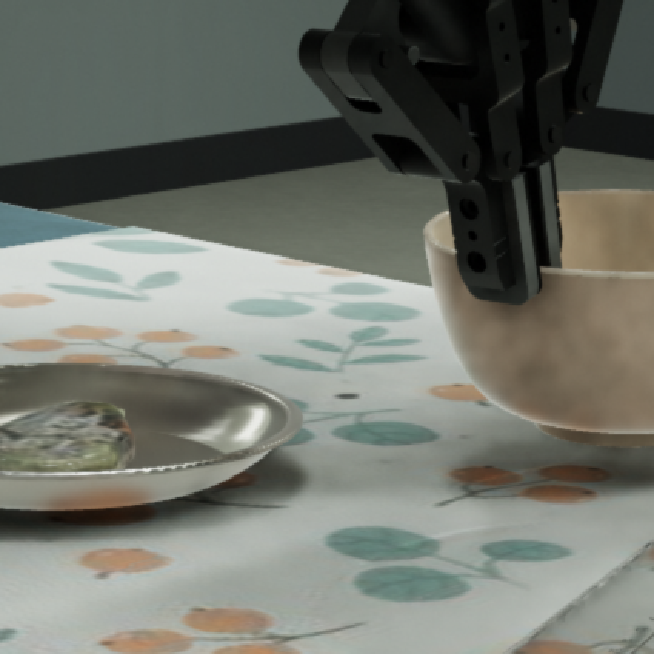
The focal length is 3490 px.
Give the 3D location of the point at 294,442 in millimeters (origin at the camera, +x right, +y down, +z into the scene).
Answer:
(-10, 35, 1056)

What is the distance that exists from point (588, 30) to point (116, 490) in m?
0.18

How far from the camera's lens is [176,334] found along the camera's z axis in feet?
3.96

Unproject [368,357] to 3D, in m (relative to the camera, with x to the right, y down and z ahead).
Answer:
(0.014, 0.010, 1.172)

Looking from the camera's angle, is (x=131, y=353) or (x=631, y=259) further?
(x=131, y=353)

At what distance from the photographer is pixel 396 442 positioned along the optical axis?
1056mm

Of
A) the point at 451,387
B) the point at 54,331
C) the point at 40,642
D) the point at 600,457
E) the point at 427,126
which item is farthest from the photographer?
the point at 54,331

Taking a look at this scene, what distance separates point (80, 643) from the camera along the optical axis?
853mm

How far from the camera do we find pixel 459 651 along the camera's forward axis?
2.785 ft

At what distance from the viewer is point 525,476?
40.05 inches

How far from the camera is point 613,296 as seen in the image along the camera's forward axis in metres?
0.97

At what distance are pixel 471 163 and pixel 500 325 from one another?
68mm

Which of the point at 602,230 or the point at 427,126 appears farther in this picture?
the point at 602,230

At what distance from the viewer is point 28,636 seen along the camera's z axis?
859 mm

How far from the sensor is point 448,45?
930mm

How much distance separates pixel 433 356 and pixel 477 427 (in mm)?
102

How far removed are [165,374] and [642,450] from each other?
0.489 ft
